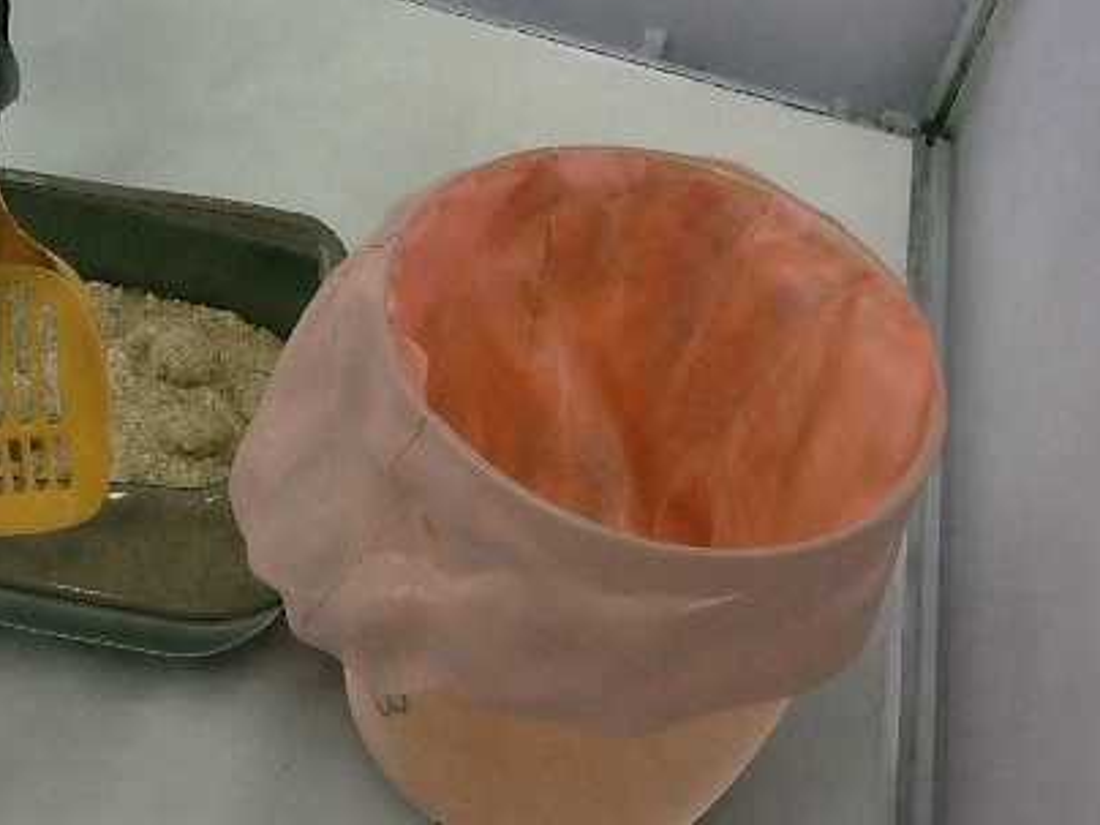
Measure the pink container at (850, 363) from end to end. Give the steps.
Physical span ≈ 26.6 cm
Endpoints: (294, 326), (898, 557)
Span in pixels = sqrt((898 - 294)^2 + (557 - 326)^2) = 647 px
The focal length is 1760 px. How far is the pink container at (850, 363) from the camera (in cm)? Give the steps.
Depth = focal length * physical span / span in pixels = 1760 * 26.6 / 647 = 72.4 cm
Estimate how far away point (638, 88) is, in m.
1.291
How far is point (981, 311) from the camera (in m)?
1.114
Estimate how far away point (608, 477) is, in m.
0.896
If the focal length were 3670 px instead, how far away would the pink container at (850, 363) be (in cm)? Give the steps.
Depth = focal length * physical span / span in pixels = 3670 * 26.6 / 647 = 150.9 cm
